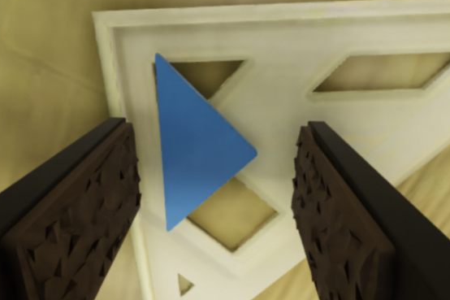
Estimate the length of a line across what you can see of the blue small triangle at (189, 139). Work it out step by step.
Physical size ≈ 2.5 cm
Edges: (160, 142), (244, 136)
Size in pixels = √((244 - 160)² + (142 - 136)²) = 84 px
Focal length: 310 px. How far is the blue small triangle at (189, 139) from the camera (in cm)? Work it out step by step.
Depth = focal length × physical size / size in pixels = 310 × 2.5 / 84 = 9.2 cm
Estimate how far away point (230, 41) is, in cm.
8.5
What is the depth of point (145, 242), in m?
0.108
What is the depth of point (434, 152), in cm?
9.5
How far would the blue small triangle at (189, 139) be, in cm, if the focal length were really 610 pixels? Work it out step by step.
Depth = focal length × physical size / size in pixels = 610 × 2.5 / 84 = 18.2 cm
